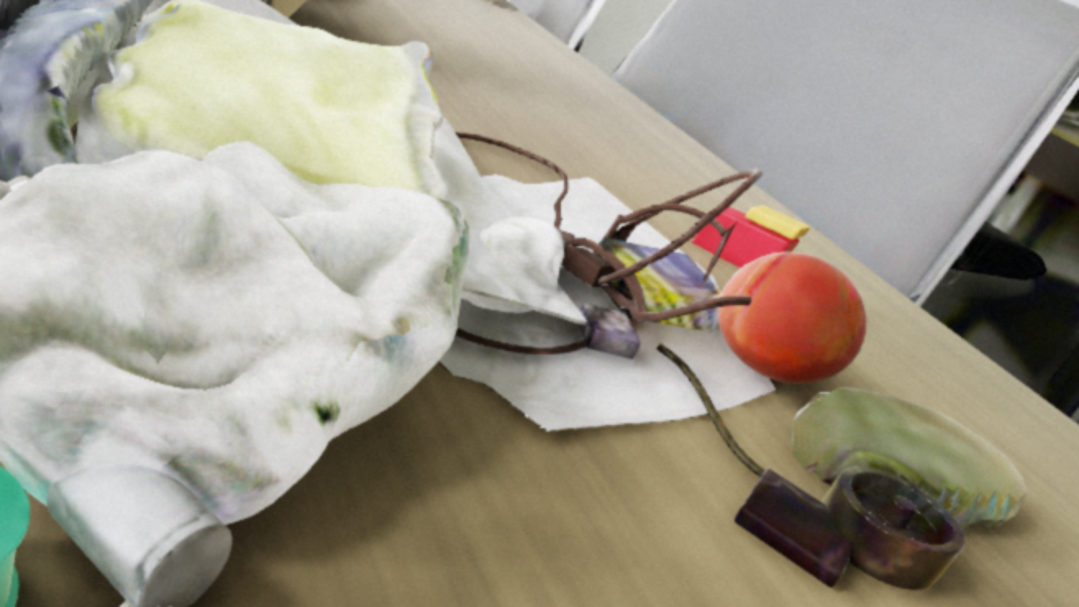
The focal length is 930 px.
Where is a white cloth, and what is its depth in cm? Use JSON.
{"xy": [292, 307], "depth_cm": 30.1}
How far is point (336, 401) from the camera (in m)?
0.30
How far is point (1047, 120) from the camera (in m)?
0.82
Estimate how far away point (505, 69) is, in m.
0.96
